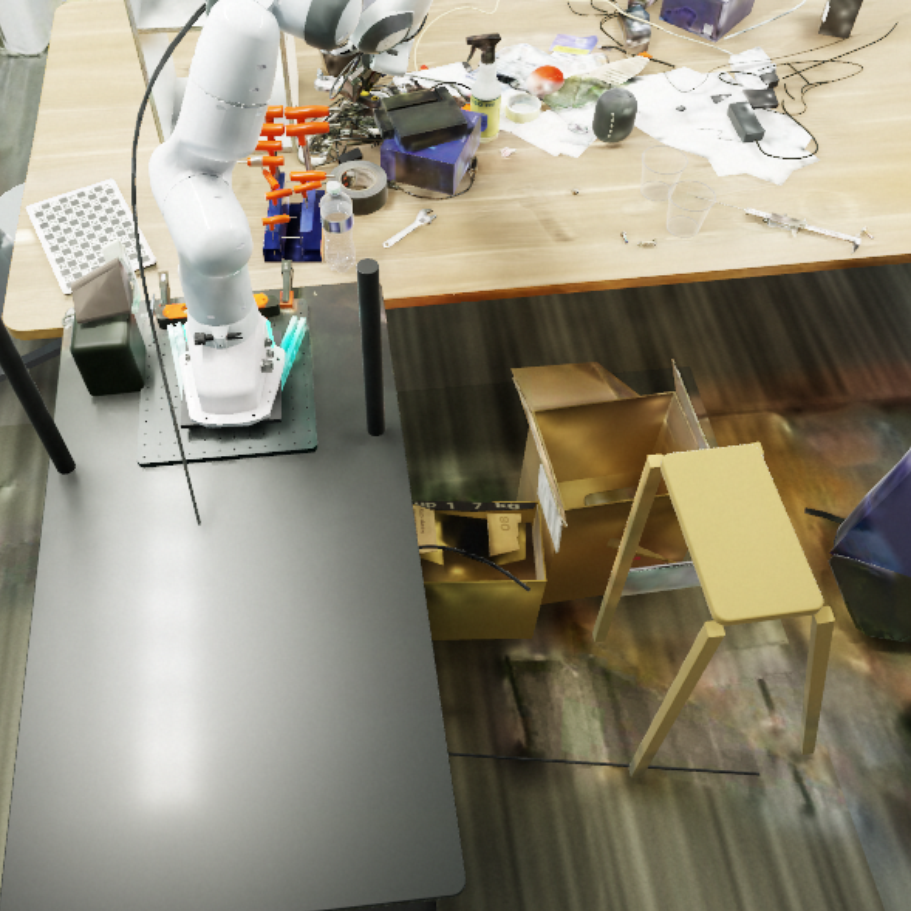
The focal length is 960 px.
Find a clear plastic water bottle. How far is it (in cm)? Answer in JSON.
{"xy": [342, 260], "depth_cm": 196.6}
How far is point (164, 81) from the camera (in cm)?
221.3
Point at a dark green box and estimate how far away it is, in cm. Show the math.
Location: (99, 353)
Edge pixels: (99, 266), (112, 394)
Size in the image = sqrt((112 - 99)^2 + (394 - 266)^2) = 129 px
Real size ≈ 22.5 cm
Depth = focal length * real size / size in the image = 960 * 22.5 / 129 = 167.4 cm
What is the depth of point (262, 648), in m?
1.43
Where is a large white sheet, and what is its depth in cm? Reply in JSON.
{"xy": [704, 113], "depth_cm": 227.7}
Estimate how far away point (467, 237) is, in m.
2.06
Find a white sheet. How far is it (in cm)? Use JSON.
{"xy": [537, 133], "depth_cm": 224.4}
